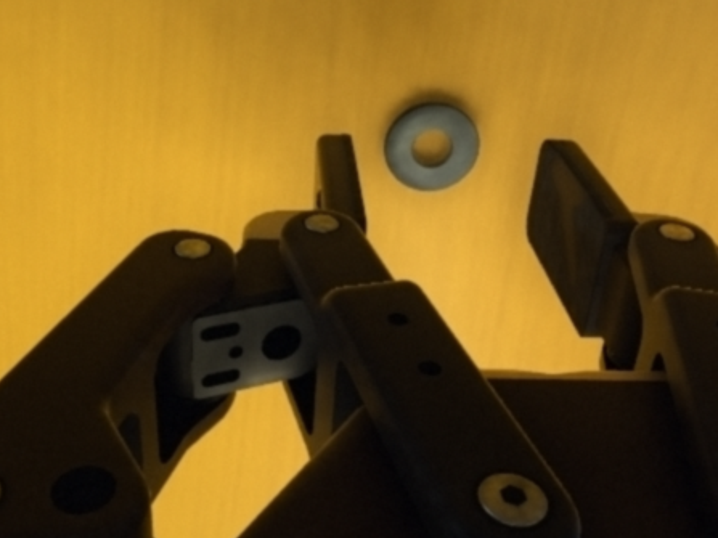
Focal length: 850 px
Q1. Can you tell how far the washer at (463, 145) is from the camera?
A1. Depth: 0.181 m.

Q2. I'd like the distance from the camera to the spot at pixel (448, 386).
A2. That's 0.088 m.

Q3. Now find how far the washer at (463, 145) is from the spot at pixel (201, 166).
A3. About 0.056 m.

